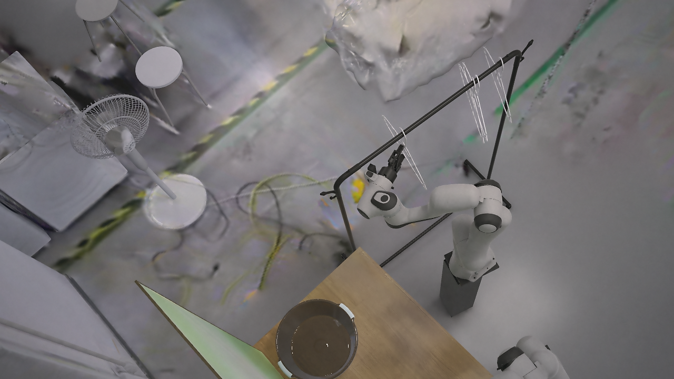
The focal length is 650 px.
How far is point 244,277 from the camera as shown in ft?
13.119

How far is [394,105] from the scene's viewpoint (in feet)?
14.291

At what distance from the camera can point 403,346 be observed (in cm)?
303.2

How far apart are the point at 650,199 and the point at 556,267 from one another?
0.717 m

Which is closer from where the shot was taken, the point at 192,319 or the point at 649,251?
the point at 192,319

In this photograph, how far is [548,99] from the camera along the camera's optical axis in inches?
167.16

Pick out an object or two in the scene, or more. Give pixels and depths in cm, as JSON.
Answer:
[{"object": "black clothes rail", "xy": [348, 172], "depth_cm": 258.2}, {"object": "dark translucent basin", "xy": [307, 355], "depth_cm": 306.2}]

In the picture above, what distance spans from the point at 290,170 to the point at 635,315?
2.217 meters

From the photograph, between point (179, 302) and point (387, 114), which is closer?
point (179, 302)

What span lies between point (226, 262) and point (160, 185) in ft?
2.036

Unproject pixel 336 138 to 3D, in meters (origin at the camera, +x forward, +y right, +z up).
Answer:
(4.306, -0.005, 0.338)

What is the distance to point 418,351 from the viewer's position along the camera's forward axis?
9.892 ft

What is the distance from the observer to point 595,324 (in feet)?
12.013

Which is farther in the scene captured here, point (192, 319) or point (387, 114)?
point (387, 114)

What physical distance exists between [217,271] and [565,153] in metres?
2.286

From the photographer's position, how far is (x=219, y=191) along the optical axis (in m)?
4.247

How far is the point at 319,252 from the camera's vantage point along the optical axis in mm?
4006

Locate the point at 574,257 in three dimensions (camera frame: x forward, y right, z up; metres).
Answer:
(3.823, 1.388, -0.396)
